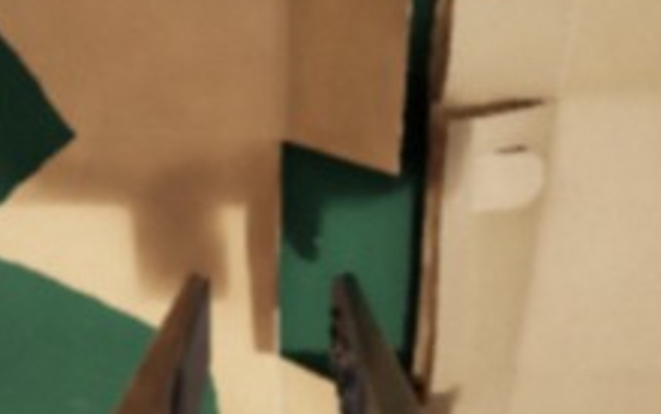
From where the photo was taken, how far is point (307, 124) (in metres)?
0.178

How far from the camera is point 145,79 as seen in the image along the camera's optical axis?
17.5 centimetres

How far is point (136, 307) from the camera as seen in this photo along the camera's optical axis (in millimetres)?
217

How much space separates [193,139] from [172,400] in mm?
90

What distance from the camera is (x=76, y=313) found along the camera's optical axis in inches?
8.52

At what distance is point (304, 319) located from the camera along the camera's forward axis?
0.226 metres

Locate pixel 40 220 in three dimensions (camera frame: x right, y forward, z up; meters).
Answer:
(-0.099, 0.196, -0.004)

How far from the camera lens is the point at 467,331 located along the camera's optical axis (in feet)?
0.691

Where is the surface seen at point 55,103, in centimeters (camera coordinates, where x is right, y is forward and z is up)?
(-8.6, 17.7, 3.2)

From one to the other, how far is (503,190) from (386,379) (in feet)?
0.290

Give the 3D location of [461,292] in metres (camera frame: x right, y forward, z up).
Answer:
(0.041, 0.201, -0.027)

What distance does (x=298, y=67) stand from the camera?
172 millimetres

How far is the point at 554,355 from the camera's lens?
0.239 meters

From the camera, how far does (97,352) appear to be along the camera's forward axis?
0.226 meters
